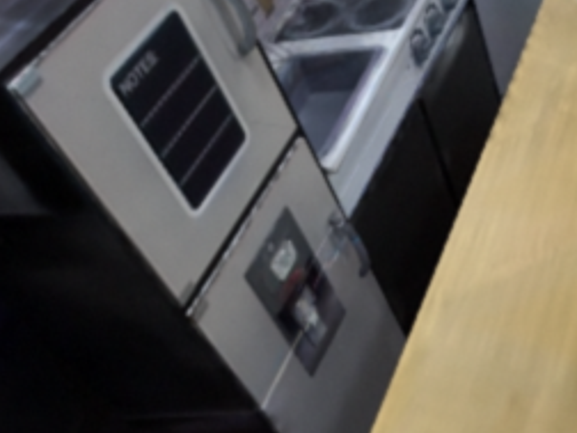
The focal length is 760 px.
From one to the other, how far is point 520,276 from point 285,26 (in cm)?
69.7

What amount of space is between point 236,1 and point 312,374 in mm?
473

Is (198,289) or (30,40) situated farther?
(198,289)

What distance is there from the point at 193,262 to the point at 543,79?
1.815ft

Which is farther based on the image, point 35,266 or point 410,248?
point 410,248

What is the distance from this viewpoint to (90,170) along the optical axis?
2.181 feet

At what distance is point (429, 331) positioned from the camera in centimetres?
79.2

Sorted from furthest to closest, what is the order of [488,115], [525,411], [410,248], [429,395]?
[488,115] → [410,248] → [429,395] → [525,411]

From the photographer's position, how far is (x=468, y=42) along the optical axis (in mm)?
1362

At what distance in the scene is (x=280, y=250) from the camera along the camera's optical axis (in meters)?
0.899

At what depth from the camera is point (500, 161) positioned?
93.1 centimetres

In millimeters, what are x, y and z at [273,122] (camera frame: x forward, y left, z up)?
(877, 17, 108)

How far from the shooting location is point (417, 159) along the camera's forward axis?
3.999ft

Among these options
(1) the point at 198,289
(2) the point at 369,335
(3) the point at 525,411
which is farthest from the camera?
(2) the point at 369,335

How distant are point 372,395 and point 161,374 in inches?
13.47

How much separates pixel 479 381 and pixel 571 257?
0.173 m

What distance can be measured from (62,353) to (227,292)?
29.5cm

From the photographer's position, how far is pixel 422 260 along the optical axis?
1.253 metres

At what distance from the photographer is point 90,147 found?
0.664 meters

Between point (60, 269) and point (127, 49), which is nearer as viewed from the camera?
point (127, 49)

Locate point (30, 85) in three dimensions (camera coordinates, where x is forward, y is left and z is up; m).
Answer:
(0.612, 0.203, 0.103)

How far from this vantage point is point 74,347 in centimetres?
95.8

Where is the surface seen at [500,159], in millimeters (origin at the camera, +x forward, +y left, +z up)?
(934, -265, 72)
